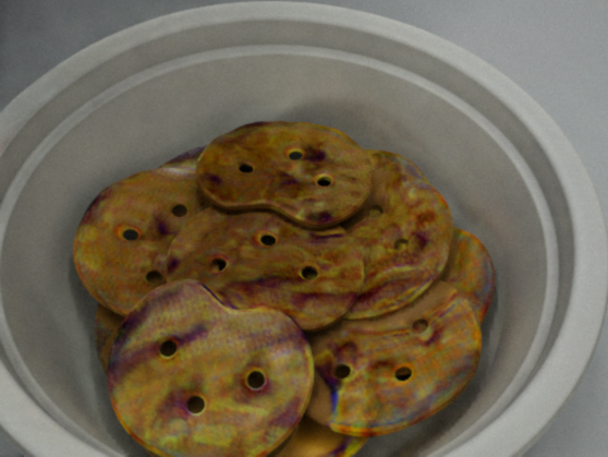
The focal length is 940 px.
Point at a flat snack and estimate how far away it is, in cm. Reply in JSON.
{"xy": [299, 178], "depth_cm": 26.1}
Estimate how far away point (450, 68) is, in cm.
26.0
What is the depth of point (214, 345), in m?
0.23
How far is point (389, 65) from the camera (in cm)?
27.0
